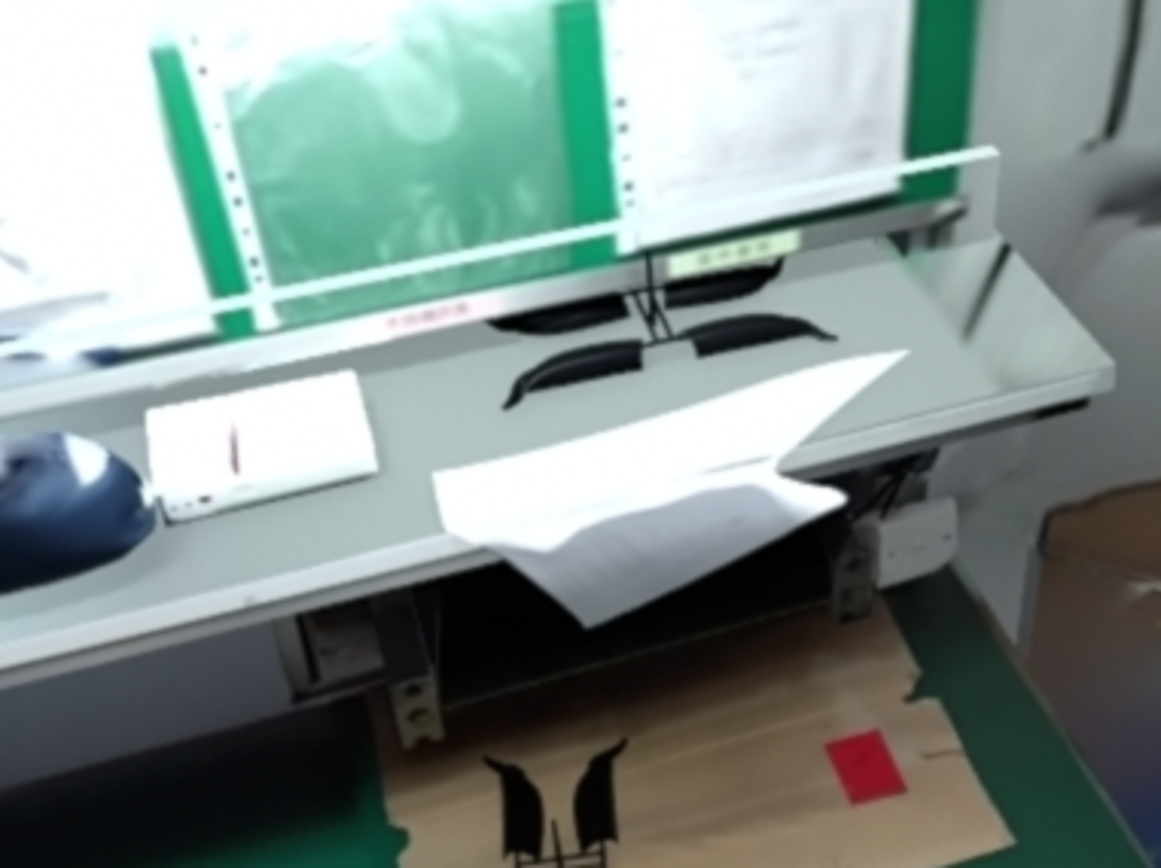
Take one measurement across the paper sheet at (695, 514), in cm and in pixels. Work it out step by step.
Actual size ≈ 11.5 cm
Edge pixels: (668, 414), (711, 569)
Size in the image = √((711 - 668)² + (569 - 414)²) = 161 px
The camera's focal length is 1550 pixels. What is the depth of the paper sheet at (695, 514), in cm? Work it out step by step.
Distance from the camera = focal length × actual size / size in the image = 1550 × 11.5 / 161 = 110.7 cm
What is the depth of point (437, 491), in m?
1.046
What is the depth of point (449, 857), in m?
1.287
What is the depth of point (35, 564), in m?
0.944
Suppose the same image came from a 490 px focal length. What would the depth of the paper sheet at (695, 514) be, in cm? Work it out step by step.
Distance from the camera = focal length × actual size / size in the image = 490 × 11.5 / 161 = 35.0 cm
